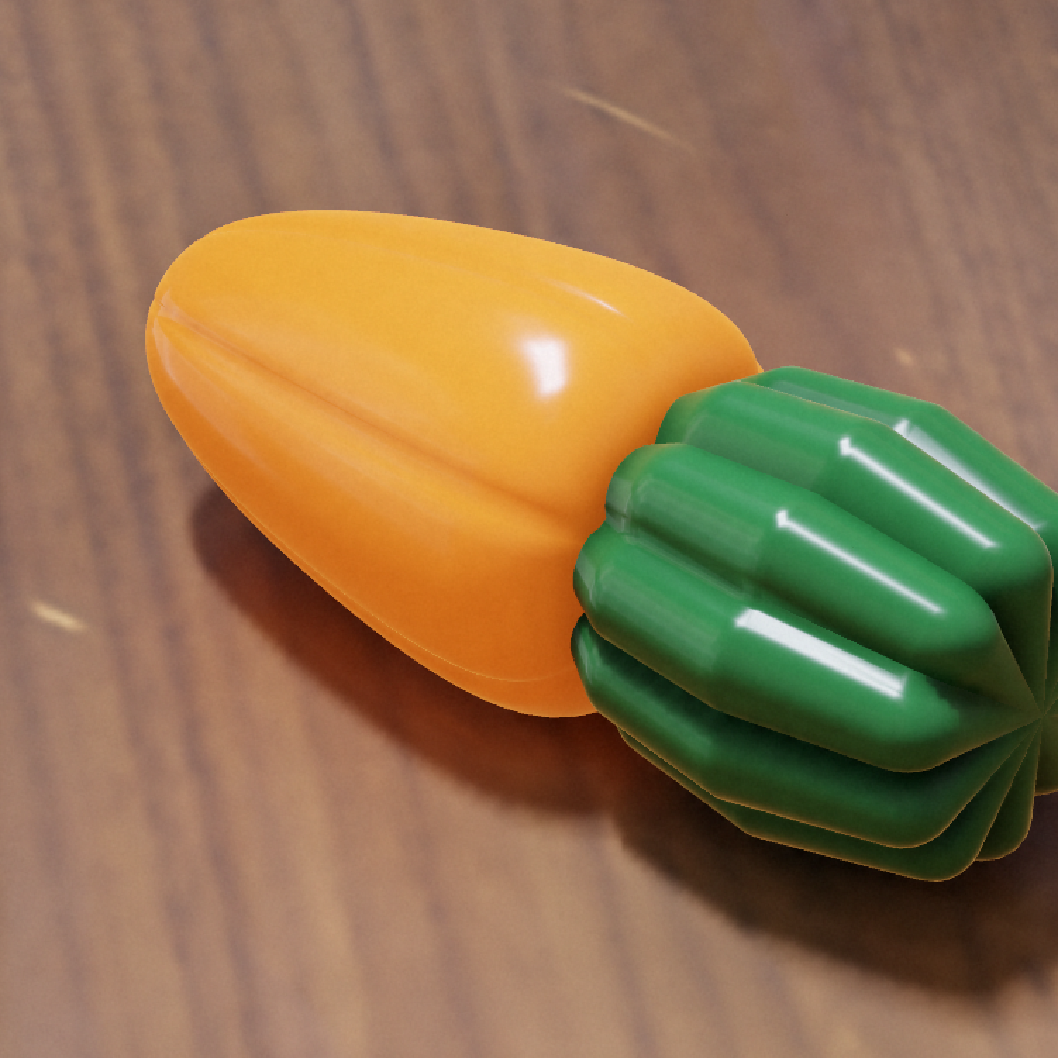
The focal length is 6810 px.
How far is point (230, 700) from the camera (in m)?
0.588
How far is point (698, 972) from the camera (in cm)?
56.2
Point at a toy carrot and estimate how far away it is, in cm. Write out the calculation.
Pixel: (621, 488)
Endpoints: (524, 713), (725, 317)
Span in the image = √((725 - 524)² + (713 - 317)²) = 444 px
Physical span ≈ 3.8 cm
Distance from the camera = focal length × physical span / span in the image = 6810 × 3.8 / 444 = 58.3 cm
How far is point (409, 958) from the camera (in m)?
0.561
